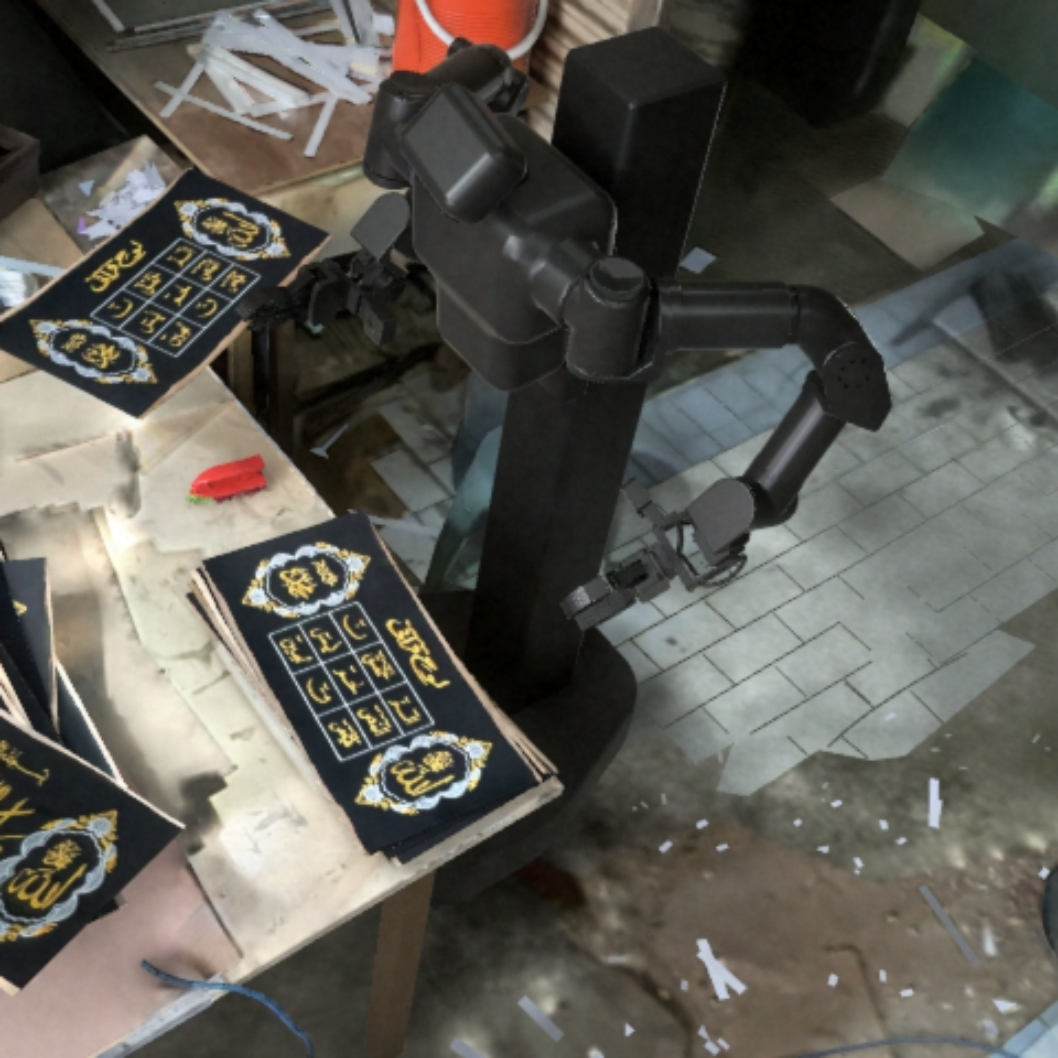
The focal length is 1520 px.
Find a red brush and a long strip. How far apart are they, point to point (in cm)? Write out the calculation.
Red brush: at (212, 490), depth ≈ 233.8 cm
Long strip: at (27, 267), depth ≈ 271.1 cm
Difference in the image plane ≈ 57.0 cm
Depth difference = 271.1 - 233.8 = 37.3 cm
Straight-line distance = sqrt(difference in the image plane^2 + depth difference^2) = sqrt(57.0^2 + 37.3^2) = 68.1 cm
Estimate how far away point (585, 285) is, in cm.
180.6
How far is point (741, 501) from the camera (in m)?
2.008
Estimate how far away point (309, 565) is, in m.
2.251
